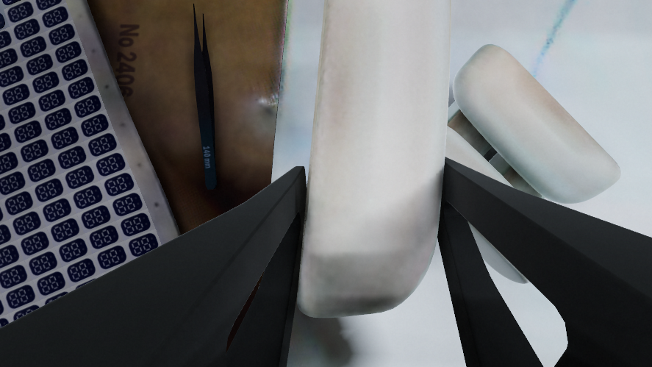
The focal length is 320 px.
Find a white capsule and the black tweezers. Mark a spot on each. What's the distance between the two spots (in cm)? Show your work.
White capsule: pixel (393, 86), depth ≈ 7.9 cm
Black tweezers: pixel (205, 118), depth ≈ 23.5 cm
Gap in the image plane ≈ 11.8 cm
Depth gap = 23.5 - 7.9 = 15.6 cm
Distance = √(gap in the image plane² + depth gap²) = √(11.8² + 15.6²) = 19.6 cm
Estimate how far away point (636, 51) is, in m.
0.259
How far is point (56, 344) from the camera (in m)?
0.029
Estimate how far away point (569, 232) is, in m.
0.045
